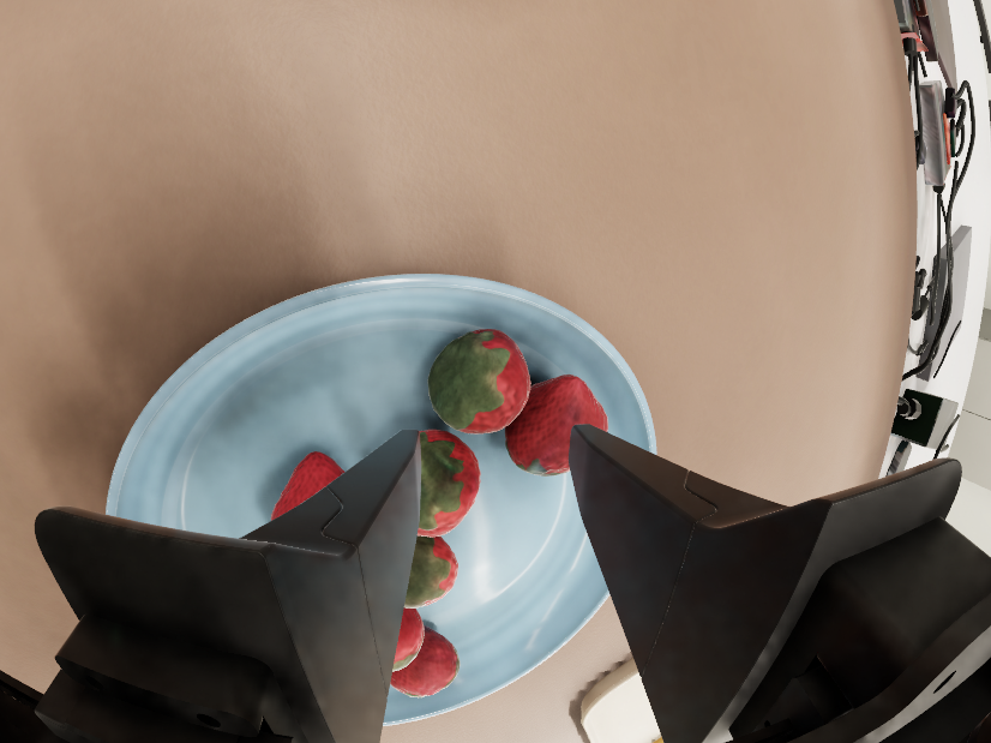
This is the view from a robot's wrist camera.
<question>How far into the scene is the strawberry near (488, 360), counting from the camera?</question>
<answer>Estimated at 5.4 inches.</answer>
<question>How far into the scene is the surface at (673, 385), counting from the camera?</question>
<answer>Estimated at 8.4 inches.</answer>
<question>How far into the scene is the surface at (488, 483), counting from the camera?</question>
<answer>Estimated at 6.8 inches.</answer>
<question>How far into the scene is the surface at (870, 209), counting from the camera?</question>
<answer>Estimated at 11.0 inches.</answer>
<question>How far left/right must the TCP travel to sit in line with the surface at (673, 385)?</question>
<answer>Roughly 3.7 inches to the right.</answer>
